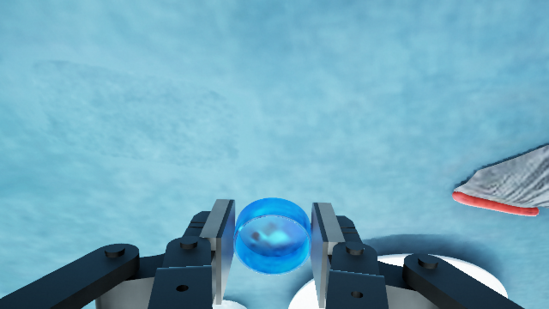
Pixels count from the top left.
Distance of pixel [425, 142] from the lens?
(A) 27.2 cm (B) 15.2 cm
(A) 27.2 cm
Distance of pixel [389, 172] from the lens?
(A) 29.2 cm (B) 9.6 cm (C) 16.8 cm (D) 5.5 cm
(A) 29.2 cm
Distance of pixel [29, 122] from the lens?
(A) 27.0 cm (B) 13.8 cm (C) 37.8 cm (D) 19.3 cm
(A) 27.0 cm
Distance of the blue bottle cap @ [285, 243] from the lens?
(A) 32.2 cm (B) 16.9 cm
(B) 16.9 cm
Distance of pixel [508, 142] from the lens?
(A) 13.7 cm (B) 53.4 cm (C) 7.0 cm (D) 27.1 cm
(D) 27.1 cm
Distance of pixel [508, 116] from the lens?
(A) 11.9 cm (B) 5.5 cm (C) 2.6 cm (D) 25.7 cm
(D) 25.7 cm
